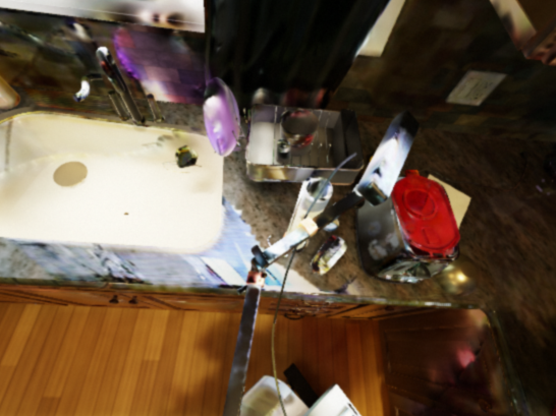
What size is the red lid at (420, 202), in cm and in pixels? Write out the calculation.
Real size ≈ 20.3 cm
Edge pixels: (410, 170), (438, 253)
Size in pixels = √((438 - 410)² + (253 - 170)²) = 88 px
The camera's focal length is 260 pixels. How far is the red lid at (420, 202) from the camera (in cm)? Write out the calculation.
Distance from the camera = focal length × real size / size in pixels = 260 × 20.3 / 88 = 60.0 cm
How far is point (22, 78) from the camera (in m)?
0.849
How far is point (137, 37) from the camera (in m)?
0.718
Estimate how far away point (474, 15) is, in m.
0.645
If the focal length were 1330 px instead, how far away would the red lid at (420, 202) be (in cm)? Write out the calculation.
Distance from the camera = focal length × real size / size in pixels = 1330 × 20.3 / 88 = 306.8 cm
